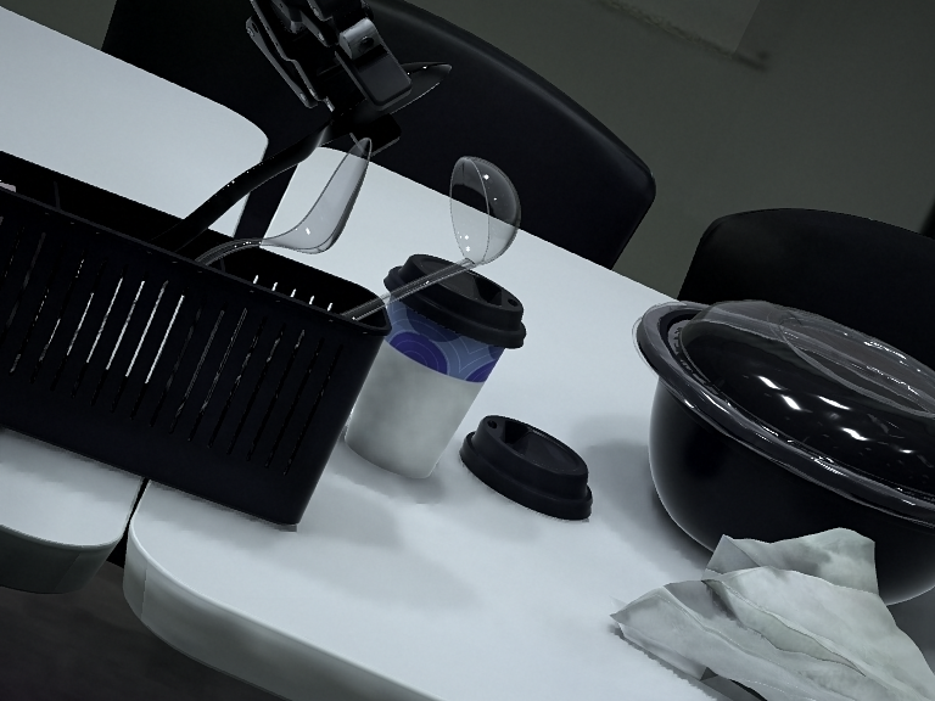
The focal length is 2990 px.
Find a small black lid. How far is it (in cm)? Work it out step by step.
Position in the image: (536, 474)
Endpoints: (467, 435), (592, 498)
Apparent span = √((592 - 467)² + (498 - 435)²) = 140 px
Real span ≈ 7.9 cm
Distance = focal length · real span / apparent span = 2990 · 7.9 / 140 = 168.7 cm
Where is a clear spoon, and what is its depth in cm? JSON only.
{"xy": [483, 200], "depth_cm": 148.6}
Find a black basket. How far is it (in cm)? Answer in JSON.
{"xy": [269, 430], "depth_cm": 143.5}
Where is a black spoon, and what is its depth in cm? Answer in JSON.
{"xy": [347, 122], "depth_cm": 147.8}
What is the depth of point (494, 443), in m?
1.655
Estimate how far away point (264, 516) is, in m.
1.451
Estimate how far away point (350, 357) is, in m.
1.427
